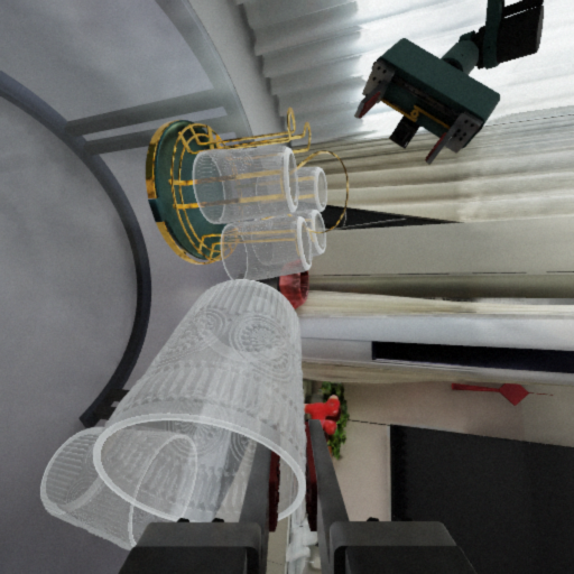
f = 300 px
Looking through the camera, point (463, 364) is about 1.41 m away.
Seen from the camera, the clear glass tumbler at (248, 182) lies at a depth of 0.29 m.
From where the picture was taken, the gold cup rack at (166, 233) is about 0.36 m away.
The gold cup rack at (166, 233) lies at a distance from point (521, 277) of about 1.58 m.
From where the picture was taken, point (521, 277) is about 1.37 m away.
The distance separating point (423, 329) and the clear glass tumbler at (248, 182) is roughly 1.34 m.
The depth at point (345, 235) is 1.64 m.
